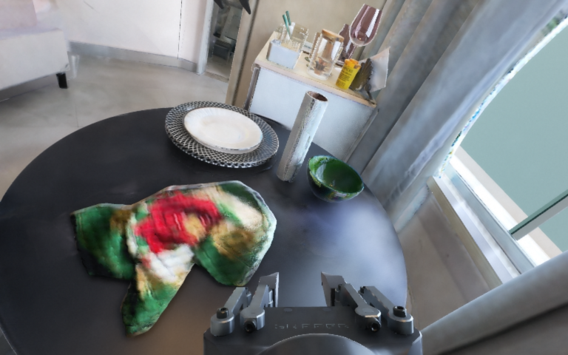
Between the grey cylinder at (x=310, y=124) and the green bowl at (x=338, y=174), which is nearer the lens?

the grey cylinder

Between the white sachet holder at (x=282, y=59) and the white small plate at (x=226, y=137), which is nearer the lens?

the white small plate

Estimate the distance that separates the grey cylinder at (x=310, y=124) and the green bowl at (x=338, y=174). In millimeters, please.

approximately 177 millimeters

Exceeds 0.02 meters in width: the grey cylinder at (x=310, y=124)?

yes

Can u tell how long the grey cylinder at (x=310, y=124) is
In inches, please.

approximately 8.1 inches

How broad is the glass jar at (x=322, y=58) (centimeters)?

approximately 6.5 centimeters

